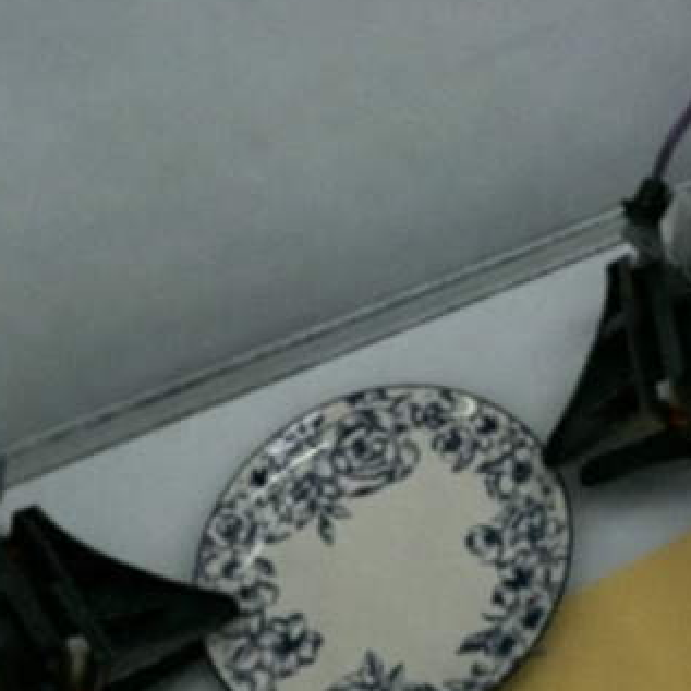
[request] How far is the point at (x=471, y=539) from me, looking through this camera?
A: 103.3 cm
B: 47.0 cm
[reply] B
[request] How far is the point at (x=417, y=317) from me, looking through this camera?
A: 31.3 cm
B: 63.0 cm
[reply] B
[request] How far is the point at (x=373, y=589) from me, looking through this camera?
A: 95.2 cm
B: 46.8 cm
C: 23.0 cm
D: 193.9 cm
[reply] B
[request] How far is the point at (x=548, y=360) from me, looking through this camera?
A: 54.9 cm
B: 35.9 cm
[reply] A
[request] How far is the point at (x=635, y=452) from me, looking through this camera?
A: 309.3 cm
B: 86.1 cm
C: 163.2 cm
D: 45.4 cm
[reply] D
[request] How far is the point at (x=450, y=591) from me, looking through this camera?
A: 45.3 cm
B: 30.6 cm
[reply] A
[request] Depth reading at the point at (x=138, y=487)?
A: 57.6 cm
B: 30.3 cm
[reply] A
